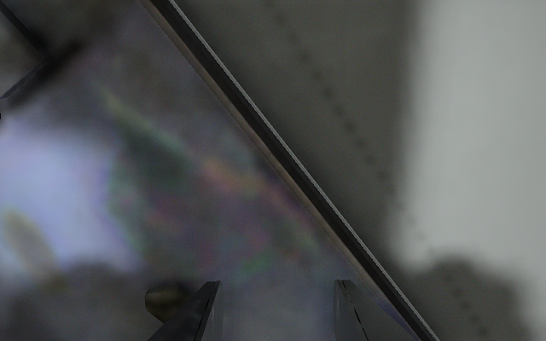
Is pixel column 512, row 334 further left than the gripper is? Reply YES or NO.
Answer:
NO
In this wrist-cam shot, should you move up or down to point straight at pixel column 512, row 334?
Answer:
Going by the hand-eye camera, the hand must shift toward pixel column 512, row 334 down.
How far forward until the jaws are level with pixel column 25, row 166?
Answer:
Along where the gripper points, the separation between its tips and pixel column 25, row 166 is 1.0 cm.
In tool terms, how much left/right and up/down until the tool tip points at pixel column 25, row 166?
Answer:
Centering the claw on pixel column 25, row 166 means moving it 4.0 cm to the left and 1.7 cm up.
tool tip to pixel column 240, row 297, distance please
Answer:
Right now, pixel column 240, row 297 is 1.4 cm from the gripper tips.
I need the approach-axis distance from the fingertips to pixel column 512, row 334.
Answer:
Only counting the approach direction, pixel column 512, row 334 is forward of the fingertip plane by 1.2 cm.
